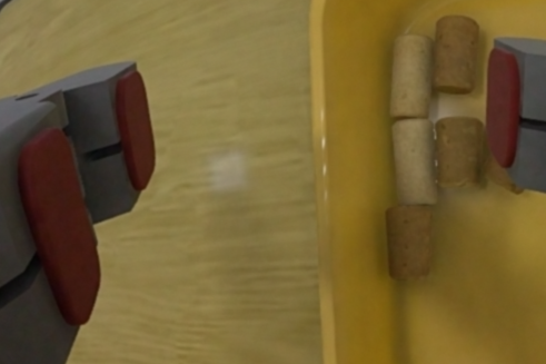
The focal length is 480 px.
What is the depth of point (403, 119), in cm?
22.7
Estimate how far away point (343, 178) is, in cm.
19.4
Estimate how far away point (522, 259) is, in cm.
21.2
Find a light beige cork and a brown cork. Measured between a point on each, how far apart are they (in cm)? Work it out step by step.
Light beige cork: at (420, 164), depth ~ 21.4 cm
Brown cork: at (447, 68), depth ~ 20.7 cm
Offset across the image ~ 4.5 cm
Depth offset = 21.4 - 20.7 = 0.7 cm
Total distance = sqrt(offset across the image**2 + depth offset**2) = sqrt(4.5**2 + 0.7**2) = 4.6 cm
